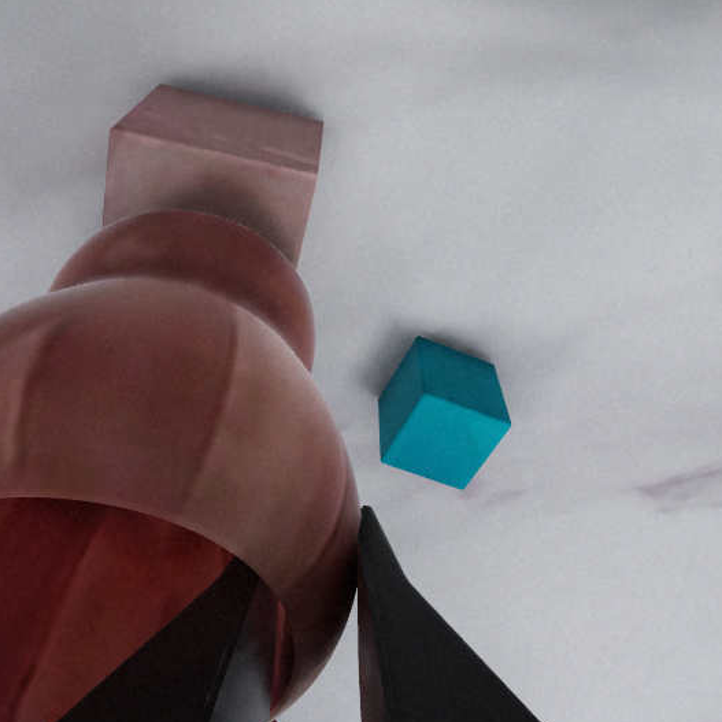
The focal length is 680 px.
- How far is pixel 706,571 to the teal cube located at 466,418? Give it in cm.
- 20.8 centimeters.
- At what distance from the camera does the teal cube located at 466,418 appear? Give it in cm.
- 26.8 centimeters.
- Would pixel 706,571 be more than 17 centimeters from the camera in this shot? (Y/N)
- Y.
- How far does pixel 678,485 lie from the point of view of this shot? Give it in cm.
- 35.1 centimeters.
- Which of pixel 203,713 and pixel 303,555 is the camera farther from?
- Pixel 303,555.
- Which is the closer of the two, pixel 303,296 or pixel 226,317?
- Pixel 226,317.
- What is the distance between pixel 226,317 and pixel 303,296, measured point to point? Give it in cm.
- 5.4 centimeters.
